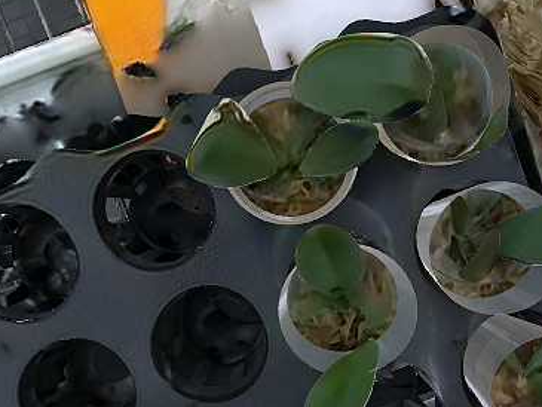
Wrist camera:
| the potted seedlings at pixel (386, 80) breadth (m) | 0.062 |
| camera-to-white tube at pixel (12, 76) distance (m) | 0.291 |
